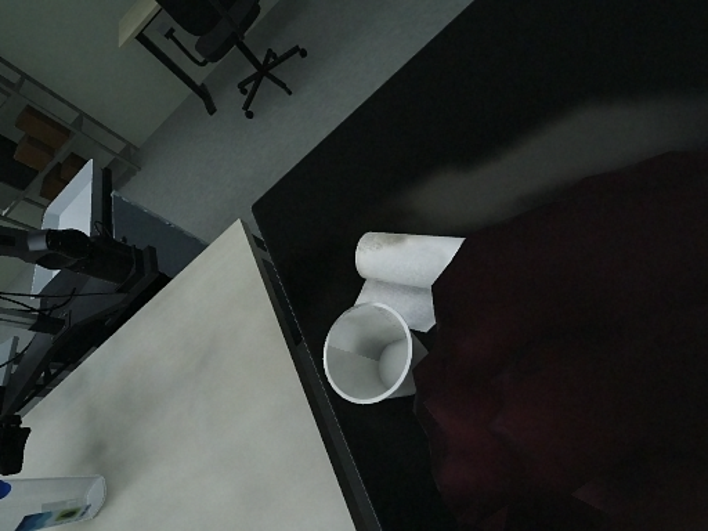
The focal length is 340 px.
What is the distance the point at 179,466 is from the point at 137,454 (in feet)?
0.408

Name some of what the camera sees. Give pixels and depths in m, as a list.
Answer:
- disposable cup (382,343): 0.326 m

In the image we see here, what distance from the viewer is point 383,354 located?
12.99 inches

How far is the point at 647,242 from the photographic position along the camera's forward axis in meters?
0.148

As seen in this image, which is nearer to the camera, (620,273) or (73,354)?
(620,273)

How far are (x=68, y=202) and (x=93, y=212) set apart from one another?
368 mm

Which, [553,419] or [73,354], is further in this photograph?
[73,354]

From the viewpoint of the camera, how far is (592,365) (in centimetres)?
13.5

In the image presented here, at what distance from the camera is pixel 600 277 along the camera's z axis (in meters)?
0.153

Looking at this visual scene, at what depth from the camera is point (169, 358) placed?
0.682 meters

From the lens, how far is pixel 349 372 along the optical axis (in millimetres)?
286

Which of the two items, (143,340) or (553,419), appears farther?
(143,340)

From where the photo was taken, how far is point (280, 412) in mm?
502

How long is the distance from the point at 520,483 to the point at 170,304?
2.537 ft

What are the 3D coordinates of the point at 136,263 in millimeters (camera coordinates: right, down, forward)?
(-494, -5, 770)

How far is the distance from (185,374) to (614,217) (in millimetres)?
689

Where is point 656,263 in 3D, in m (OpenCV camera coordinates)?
(0.128, -0.001, 0.144)

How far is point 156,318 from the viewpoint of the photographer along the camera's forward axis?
2.495 ft
